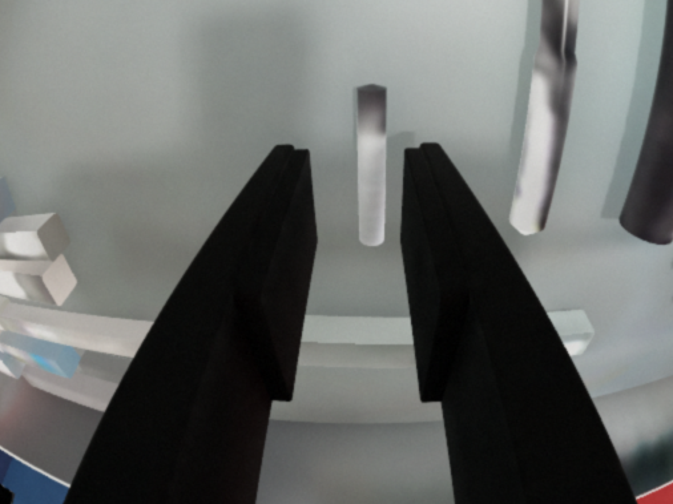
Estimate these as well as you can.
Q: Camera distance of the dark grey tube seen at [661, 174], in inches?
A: 2.5 inches, roughly.
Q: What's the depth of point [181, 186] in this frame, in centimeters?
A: Somewhere near 9.3 centimeters.
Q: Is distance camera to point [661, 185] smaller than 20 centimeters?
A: yes
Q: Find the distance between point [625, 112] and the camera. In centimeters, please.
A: Close to 6.9 centimeters.
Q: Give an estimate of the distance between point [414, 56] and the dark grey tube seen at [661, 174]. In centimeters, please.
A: Somewhere around 6.9 centimeters.
